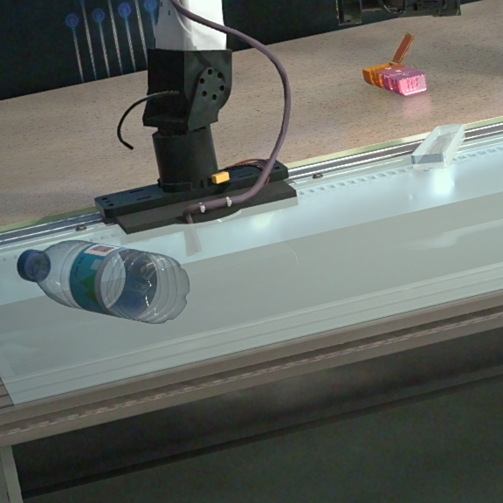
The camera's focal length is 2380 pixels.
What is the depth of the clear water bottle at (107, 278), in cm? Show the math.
Physical span ≈ 6.2 cm
Edges: (100, 313), (114, 245)
Span in the image = √((114 - 100)² + (313 - 245)²) = 69 px
Distance from the camera = focal length × physical span / span in the image = 2380 × 6.2 / 69 = 213.9 cm
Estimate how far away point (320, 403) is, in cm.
208.2
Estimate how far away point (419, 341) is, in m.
2.020
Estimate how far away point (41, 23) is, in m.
3.232
